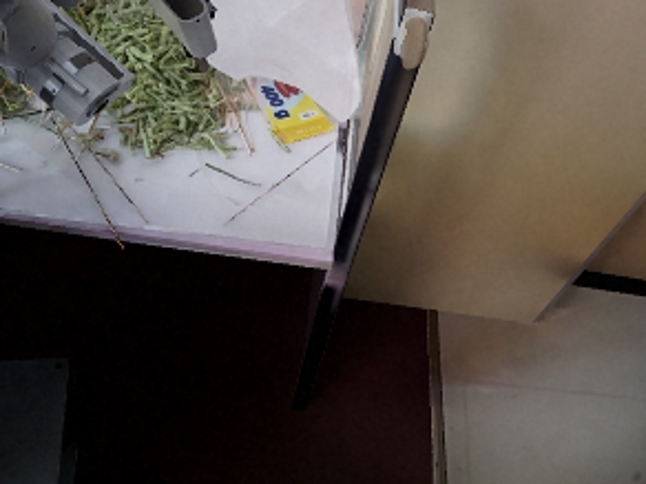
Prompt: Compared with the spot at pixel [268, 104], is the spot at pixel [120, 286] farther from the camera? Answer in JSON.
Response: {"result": true}

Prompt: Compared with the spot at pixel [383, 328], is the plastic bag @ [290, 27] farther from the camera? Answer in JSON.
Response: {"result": false}

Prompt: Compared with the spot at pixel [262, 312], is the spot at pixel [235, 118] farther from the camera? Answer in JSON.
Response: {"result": false}

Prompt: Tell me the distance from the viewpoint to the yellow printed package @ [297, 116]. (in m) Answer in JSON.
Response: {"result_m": 1.23}

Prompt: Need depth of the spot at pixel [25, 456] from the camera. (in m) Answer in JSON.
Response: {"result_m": 1.25}

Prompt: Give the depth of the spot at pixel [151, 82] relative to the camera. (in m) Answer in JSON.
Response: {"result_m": 1.18}

